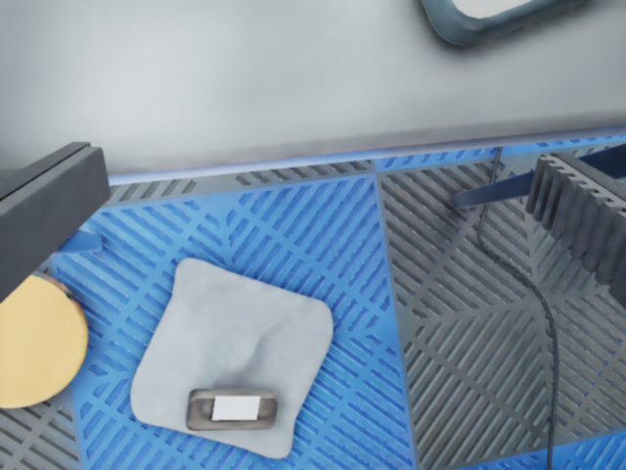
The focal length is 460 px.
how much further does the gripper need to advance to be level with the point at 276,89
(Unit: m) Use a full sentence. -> The approach depth from the fingertips to the point at 276,89 is about 0.049 metres.
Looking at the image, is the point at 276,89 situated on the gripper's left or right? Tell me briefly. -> The point at 276,89 lies to the gripper's left.
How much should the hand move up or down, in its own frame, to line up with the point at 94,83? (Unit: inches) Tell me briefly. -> It's 0.4 inches up in the gripper's frame.
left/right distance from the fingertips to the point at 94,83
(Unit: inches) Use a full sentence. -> For the fingers to line up with the point at 94,83, the hand should shift 2.7 inches left.
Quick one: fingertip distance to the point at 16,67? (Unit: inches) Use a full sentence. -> The straight-line distance between the gripper tips and the point at 16,67 is 4.3 inches.
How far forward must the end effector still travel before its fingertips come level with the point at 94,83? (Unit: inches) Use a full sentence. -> Counting only the direction the gripper points, the point at 94,83 is ahead of the jaw tips by 2.1 inches.
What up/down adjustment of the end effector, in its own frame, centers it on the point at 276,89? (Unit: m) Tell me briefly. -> Move 0.010 metres up.
